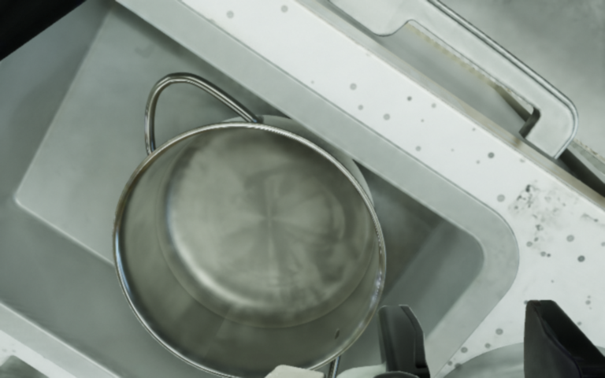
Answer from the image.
The estimated depth of the spot at pixel x=246, y=47 from the camera is 0.278 m.
The estimated depth of the silver pot near x=253, y=223 from the camera is 0.372 m.
The distance from the camera to the spot at pixel x=307, y=105 is 0.281 m.
The spot at pixel x=62, y=6 sits 0.040 m from the camera.
From the viewpoint of this photo, the spot at pixel x=167, y=319 is 0.343 m away.
Of the spot at pixel x=604, y=141 and the spot at pixel x=79, y=25, the one with the larger depth is the spot at pixel x=604, y=141.
From the viewpoint of this photo, the spot at pixel x=408, y=302 is 0.343 m away.
